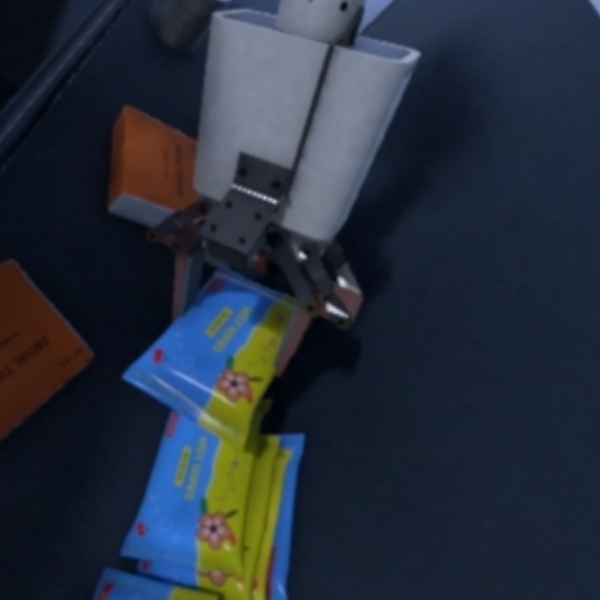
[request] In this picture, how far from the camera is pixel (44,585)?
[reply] about 0.225 m
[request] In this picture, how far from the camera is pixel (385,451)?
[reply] about 0.305 m
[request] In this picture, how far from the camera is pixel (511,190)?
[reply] about 0.367 m
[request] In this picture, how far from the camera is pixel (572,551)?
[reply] about 0.222 m
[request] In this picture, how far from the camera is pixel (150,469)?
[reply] about 0.311 m
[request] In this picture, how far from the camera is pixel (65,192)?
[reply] about 0.344 m
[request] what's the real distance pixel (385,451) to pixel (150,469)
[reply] about 0.174 m
